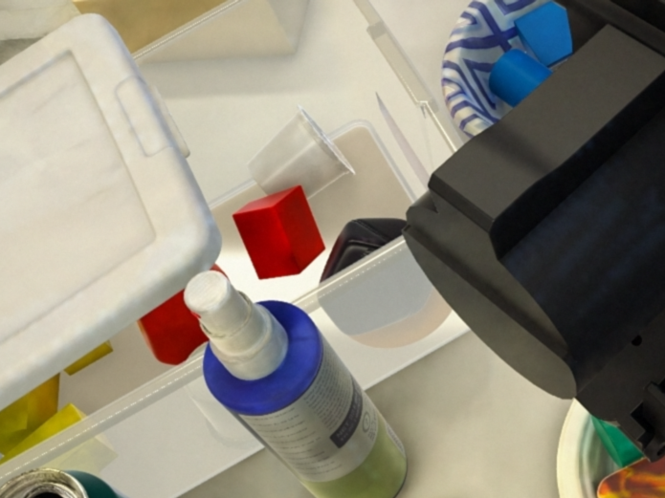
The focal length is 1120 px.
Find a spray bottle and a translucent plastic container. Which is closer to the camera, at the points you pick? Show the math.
Spray bottle: at (296, 421), depth ≈ 46.0 cm
Translucent plastic container: at (301, 145), depth ≈ 62.6 cm
Compare the depths: 46.0 < 62.6
Closer to the camera: spray bottle
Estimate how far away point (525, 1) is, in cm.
65.8
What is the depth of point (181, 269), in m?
0.49
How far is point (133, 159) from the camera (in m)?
0.53
